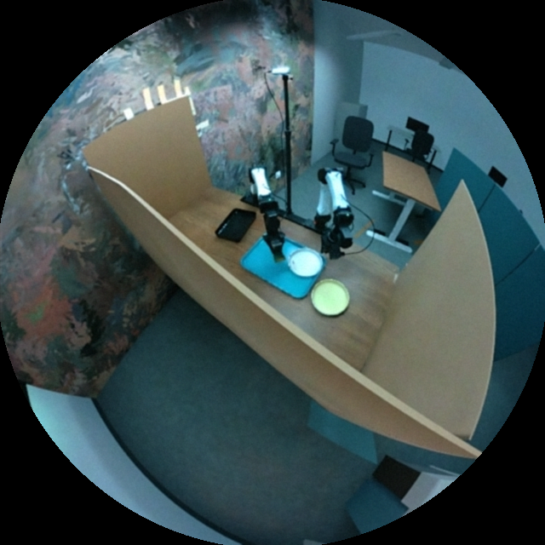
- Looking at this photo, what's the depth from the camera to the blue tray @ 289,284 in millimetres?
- 965 mm
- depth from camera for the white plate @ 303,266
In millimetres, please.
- 1014 mm
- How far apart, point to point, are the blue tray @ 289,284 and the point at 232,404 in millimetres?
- 1094 mm
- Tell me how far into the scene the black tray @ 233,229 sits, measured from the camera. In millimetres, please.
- 1199 mm
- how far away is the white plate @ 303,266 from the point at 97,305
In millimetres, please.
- 1555 mm
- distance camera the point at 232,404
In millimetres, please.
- 1237 mm
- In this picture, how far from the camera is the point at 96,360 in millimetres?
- 1101 mm
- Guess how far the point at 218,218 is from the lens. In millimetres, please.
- 1285 mm
